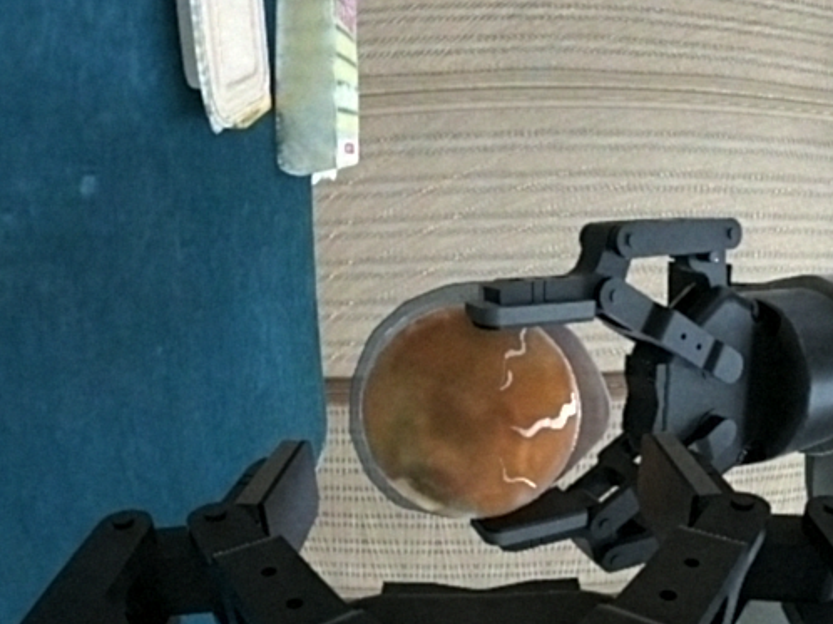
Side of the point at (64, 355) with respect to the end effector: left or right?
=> Hmm, left.
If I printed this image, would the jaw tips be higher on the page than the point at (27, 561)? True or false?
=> True.
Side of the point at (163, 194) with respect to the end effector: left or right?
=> Hmm, left.
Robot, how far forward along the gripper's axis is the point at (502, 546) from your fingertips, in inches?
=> The point at (502, 546) is 1.1 inches ahead.
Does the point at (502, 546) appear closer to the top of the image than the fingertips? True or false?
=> False.
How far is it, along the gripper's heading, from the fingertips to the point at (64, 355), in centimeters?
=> 9.4 centimeters more.
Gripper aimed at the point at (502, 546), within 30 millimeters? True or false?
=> False
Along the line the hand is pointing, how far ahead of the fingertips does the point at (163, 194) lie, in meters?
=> Roughly 0.215 meters.
